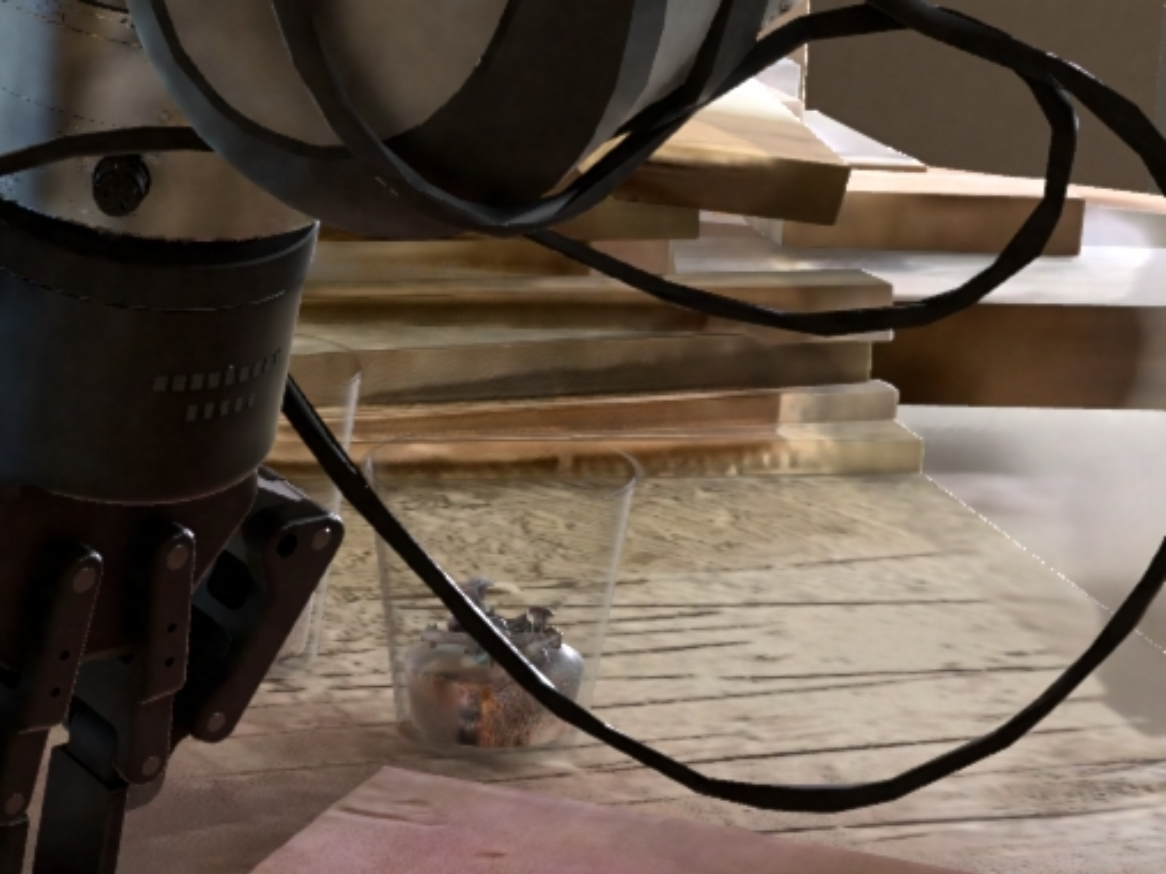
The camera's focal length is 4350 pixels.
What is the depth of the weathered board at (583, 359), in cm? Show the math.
True size ≈ 2.2 cm
Edges: (583, 329), (583, 399)
Apparent size = 399 - 329 = 70 px
Depth = focal length * true size / apparent size = 4350 * 2.2 / 70 = 136.7 cm
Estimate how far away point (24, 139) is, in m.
0.848
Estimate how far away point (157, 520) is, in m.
0.930
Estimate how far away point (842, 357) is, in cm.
135.6
